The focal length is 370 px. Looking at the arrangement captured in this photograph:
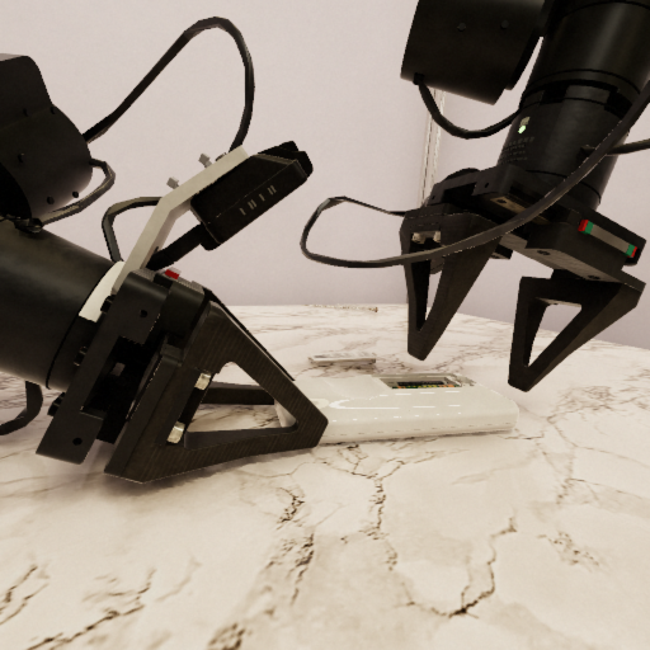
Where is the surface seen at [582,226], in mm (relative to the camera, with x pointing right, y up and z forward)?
(123, 47, 175)

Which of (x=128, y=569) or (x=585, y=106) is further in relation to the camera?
(x=585, y=106)

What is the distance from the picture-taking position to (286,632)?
0.088 meters

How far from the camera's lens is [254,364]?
141 millimetres

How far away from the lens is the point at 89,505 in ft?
0.411

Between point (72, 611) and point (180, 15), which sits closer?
point (72, 611)

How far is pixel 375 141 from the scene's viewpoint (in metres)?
0.787

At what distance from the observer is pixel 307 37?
2.165 feet

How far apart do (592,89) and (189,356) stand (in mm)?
219

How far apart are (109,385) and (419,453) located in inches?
5.55

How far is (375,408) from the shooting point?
18.5 centimetres

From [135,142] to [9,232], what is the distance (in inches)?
19.84

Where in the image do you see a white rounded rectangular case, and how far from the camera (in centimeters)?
(366, 399), 18.7 centimeters

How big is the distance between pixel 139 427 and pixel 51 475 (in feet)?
0.168

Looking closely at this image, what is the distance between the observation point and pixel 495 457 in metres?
0.179

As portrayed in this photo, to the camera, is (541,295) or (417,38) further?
(541,295)

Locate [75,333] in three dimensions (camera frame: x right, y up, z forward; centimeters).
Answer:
(-8.8, -0.3, 13.0)

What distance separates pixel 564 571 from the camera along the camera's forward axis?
11.3 cm
